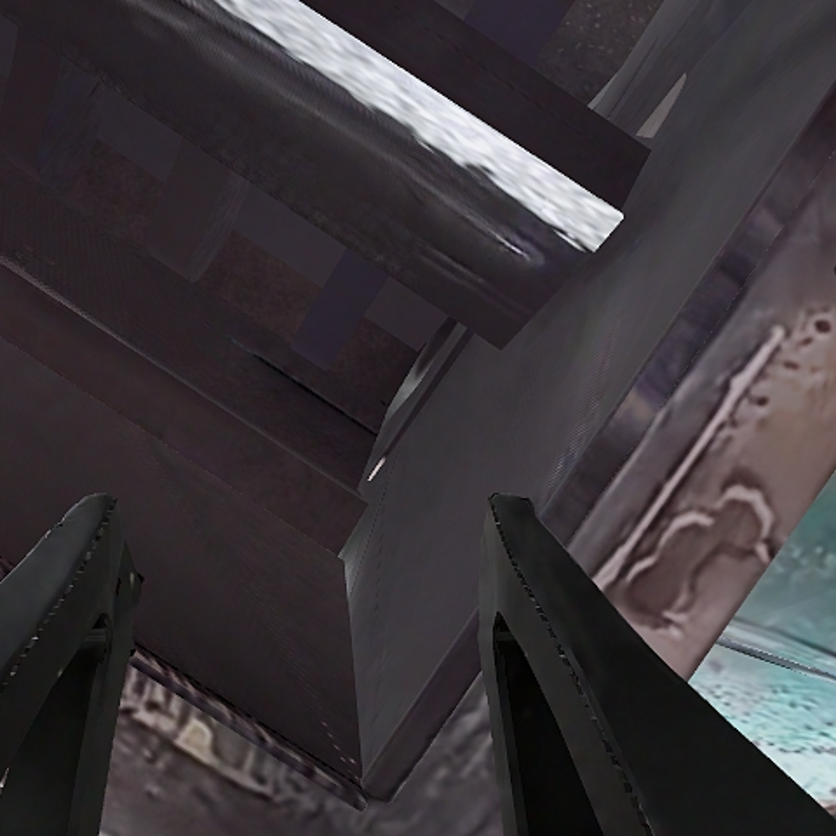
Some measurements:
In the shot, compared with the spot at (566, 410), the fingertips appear lower.
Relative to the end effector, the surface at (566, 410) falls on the right.
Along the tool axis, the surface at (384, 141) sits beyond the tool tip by 25.2 cm.
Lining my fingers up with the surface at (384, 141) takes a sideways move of 2.6 cm right.
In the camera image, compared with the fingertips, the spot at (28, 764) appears lower.
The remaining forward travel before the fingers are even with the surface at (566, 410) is 13.4 cm.
